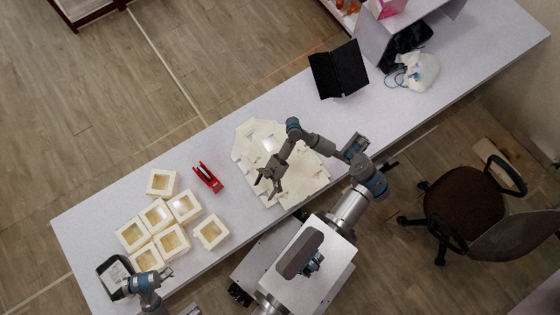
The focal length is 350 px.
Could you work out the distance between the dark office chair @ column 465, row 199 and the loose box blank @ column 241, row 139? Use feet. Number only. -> 4.7
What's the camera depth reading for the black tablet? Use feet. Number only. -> 6.1
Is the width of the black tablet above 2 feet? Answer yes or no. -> no
